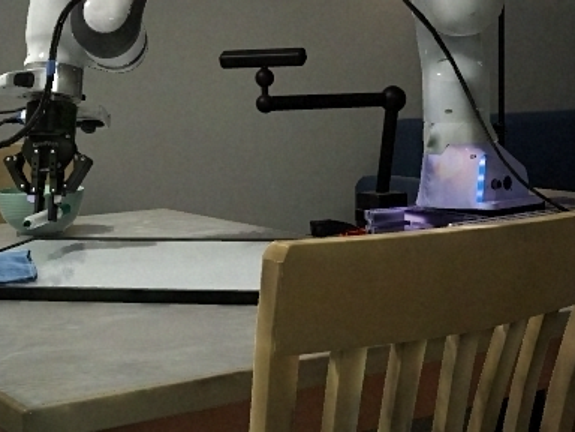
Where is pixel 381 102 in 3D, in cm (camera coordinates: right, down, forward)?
(19.1, -23.1, 246.0)

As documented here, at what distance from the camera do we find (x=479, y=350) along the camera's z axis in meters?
1.278

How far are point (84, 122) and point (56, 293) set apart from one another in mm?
462

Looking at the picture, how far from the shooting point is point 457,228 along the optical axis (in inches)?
40.38

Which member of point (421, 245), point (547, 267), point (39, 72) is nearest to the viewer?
point (421, 245)

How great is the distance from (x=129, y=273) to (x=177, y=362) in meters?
0.431

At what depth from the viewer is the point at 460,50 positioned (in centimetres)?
198.0

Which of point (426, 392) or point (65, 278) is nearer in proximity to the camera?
point (426, 392)

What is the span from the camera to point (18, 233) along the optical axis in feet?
6.891

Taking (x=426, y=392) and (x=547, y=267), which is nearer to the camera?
(x=547, y=267)

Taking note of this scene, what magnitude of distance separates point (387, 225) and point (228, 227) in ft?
0.923

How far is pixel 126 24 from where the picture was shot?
170.4cm

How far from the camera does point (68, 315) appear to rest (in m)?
1.390

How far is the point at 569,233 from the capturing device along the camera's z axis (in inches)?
43.36

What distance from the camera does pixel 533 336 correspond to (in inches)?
46.24

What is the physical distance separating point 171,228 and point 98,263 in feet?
1.491

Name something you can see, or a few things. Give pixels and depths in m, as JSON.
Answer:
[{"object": "chair", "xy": [470, 278], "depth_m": 1.040}]

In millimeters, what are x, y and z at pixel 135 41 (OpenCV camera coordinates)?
(-218, -251, 1739)
